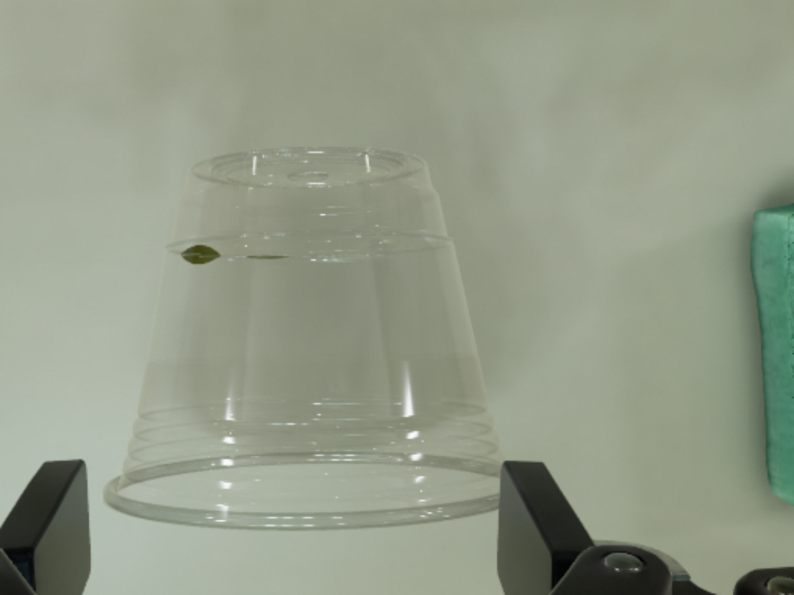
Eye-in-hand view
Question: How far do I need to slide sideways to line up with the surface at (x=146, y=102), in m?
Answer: Around 0.037 metres left.

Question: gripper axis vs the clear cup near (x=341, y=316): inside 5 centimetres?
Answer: Yes.

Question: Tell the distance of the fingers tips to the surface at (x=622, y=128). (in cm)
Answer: Approximately 14.0 centimetres.

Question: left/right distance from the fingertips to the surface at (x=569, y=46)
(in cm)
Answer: That's 7.0 centimetres right.

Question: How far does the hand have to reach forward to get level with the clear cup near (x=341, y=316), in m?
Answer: I'd say 0.020 metres.

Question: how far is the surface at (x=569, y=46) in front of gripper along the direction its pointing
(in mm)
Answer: Around 93 millimetres to go.

